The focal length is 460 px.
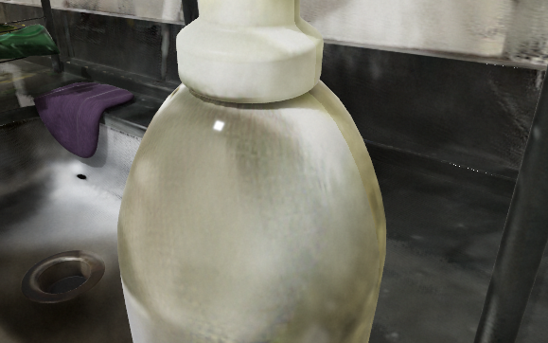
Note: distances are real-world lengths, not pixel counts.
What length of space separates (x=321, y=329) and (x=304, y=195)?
2.5cm

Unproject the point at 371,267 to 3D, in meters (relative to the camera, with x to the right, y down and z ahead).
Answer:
(0.018, 0.018, 0.087)

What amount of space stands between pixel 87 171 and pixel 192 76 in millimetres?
722

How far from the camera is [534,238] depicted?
7.23 inches

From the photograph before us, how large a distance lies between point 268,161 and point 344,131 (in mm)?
17

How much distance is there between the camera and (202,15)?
0.250ft

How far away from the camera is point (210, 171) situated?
0.074 m

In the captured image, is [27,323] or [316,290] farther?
[27,323]

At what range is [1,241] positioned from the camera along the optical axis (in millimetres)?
595

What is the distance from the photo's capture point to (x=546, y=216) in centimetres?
17.9

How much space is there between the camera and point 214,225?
0.075 metres

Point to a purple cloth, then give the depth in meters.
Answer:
[65,122], 0.701 meters

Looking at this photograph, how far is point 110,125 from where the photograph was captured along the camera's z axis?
0.675m

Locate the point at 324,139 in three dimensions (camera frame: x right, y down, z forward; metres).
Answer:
(0.008, -0.005, 0.078)

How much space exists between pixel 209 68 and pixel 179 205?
0.023m

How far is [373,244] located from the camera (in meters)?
0.087

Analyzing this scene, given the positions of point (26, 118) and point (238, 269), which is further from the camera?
point (26, 118)

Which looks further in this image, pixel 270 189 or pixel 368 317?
pixel 368 317
